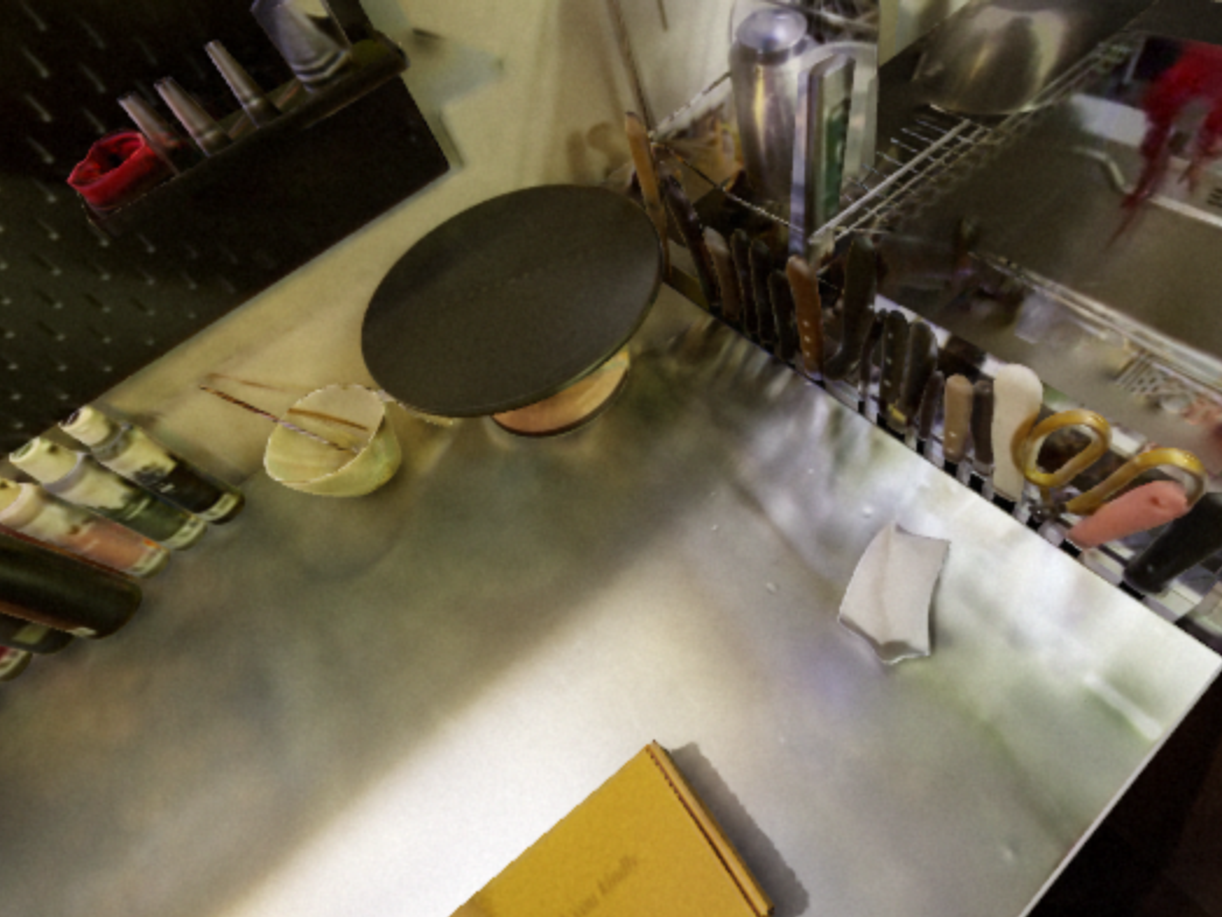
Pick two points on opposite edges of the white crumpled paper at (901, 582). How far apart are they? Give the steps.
Physical size ≈ 10.4 cm
Opposite edges: (876, 655), (918, 534)
Size in the image = √((918 − 876)² + (655 − 534)²) = 128 px
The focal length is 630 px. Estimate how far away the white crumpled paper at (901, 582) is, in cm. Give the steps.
Depth = focal length × physical size / size in the image = 630 × 10.4 / 128 = 51.2 cm
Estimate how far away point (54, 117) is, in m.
0.447
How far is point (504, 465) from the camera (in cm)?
64.8
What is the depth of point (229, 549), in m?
0.665
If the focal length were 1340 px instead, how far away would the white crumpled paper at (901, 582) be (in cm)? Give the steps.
Depth = focal length × physical size / size in the image = 1340 × 10.4 / 128 = 108.9 cm
